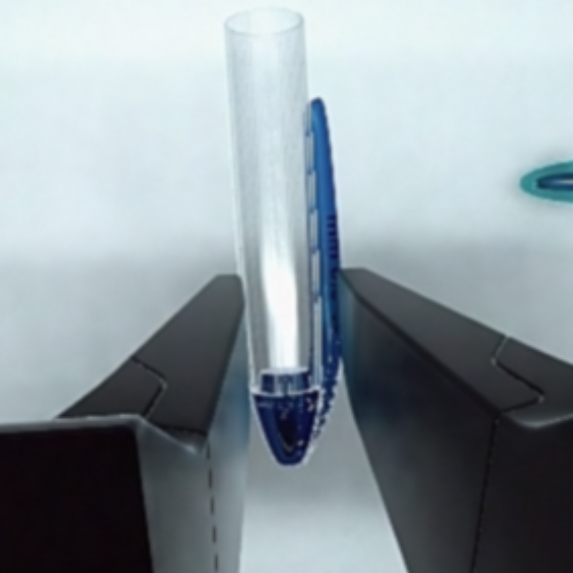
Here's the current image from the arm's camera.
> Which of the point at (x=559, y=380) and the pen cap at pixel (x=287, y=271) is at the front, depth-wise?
The point at (x=559, y=380).
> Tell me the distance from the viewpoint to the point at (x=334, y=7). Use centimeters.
~16.2cm.
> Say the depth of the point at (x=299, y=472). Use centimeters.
~16.9cm.
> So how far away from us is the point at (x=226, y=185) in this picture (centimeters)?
~16.3cm.
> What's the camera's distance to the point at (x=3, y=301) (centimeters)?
~16.1cm.
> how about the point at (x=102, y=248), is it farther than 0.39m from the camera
Nope.
